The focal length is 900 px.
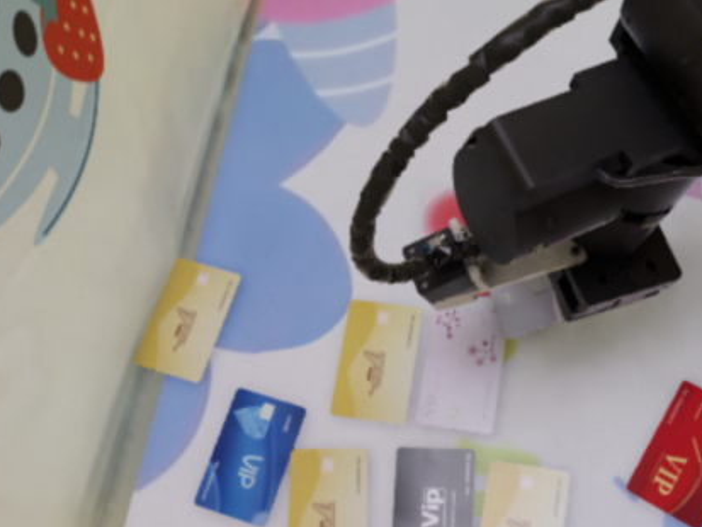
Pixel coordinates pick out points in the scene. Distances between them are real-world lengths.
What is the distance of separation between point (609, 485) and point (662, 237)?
7.27 inches

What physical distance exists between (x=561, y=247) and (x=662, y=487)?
7.97 inches

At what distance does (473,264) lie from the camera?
47.8 centimetres

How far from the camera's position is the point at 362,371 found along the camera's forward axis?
64.3cm

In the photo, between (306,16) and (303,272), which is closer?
(303,272)

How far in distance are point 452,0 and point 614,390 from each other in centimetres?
34.1

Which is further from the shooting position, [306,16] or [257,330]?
[306,16]

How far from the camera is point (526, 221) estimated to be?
0.38 metres

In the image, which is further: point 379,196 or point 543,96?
point 543,96

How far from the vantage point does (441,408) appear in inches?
24.54

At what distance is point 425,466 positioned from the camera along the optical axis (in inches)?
24.10

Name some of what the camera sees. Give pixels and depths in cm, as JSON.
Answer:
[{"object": "blue card", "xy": [247, 437], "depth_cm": 64.4}, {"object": "red card", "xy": [690, 446], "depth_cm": 58.2}, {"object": "pale pink floral card", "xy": [466, 386], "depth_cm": 62.5}]

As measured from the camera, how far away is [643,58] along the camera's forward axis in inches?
15.57

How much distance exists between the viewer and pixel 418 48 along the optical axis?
2.379 ft

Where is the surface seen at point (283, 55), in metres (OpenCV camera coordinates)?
(-0.054, -0.169, 0.747)

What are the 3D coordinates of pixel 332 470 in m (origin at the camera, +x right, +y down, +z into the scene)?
(-0.013, 0.143, 0.624)

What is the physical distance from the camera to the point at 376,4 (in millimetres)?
746

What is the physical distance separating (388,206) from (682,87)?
34.8 cm
